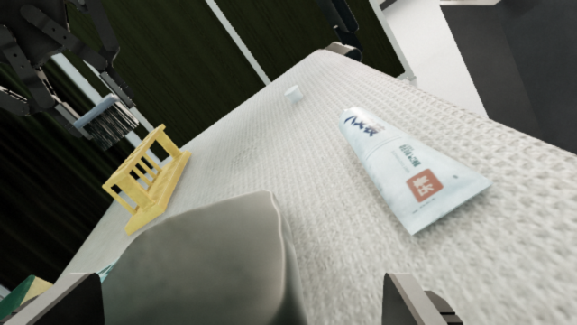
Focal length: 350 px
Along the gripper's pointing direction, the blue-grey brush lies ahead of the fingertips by 174 millimeters.
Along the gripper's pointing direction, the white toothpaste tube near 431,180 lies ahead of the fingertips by 107 millimeters.
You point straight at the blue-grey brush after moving 125 millimeters to the left and 48 millimeters up.
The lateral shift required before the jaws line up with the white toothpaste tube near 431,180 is 102 millimeters to the right.
